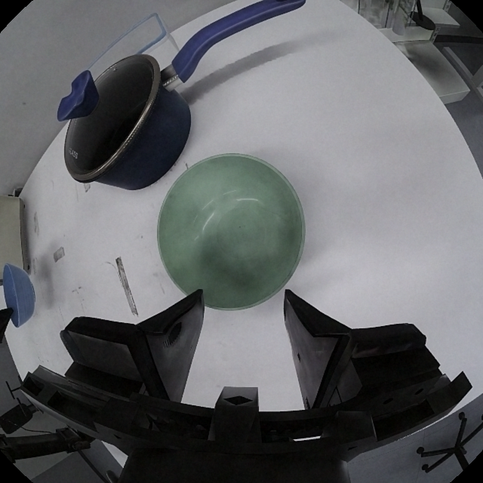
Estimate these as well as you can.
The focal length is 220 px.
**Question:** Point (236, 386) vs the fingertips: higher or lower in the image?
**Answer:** Lower

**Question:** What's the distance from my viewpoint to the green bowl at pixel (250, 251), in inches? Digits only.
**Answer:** 8.9

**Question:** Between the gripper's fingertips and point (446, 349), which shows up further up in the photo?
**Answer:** The gripper's fingertips

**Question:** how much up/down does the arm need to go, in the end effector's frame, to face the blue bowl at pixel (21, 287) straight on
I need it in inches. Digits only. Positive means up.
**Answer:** -3.5

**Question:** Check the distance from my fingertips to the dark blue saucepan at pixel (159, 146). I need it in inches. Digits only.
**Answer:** 7.3

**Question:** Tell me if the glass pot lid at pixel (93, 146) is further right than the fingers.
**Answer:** No

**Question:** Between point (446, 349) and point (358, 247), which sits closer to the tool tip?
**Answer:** point (358, 247)

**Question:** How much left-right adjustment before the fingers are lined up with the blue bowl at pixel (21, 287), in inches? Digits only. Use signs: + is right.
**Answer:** -16.4

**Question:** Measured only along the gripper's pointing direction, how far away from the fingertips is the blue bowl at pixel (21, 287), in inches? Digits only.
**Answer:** 3.7

